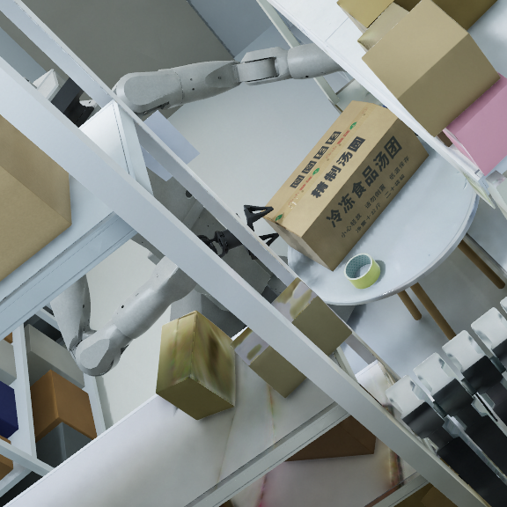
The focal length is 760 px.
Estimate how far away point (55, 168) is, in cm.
131.5
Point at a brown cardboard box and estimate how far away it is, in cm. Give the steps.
Location: (378, 171)
Edge pixels: (309, 152), (381, 212)
Size in pixels = √((381 - 309)² + (212 - 152)²) = 94 px
Physical size ≈ 28.2 cm
Depth = focal length · physical size / size in pixels = 760 · 28.2 / 94 = 228.0 cm
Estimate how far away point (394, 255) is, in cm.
204.7
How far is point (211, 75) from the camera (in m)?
2.36
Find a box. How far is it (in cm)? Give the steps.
Location: (411, 70)
Edge pixels: (395, 24), (468, 106)
Size in pixels = √((468 - 395)² + (106 - 24)²) = 110 px
Physical size ≈ 19.1 cm
Depth = focal length · physical size / size in pixels = 760 · 19.1 / 110 = 132.0 cm
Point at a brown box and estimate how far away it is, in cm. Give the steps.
Location: (197, 393)
Edge pixels: (195, 310), (195, 419)
Size in pixels = 419 - 310 = 109 px
Physical size ≈ 25.1 cm
Depth = focal length · physical size / size in pixels = 760 · 25.1 / 109 = 175.0 cm
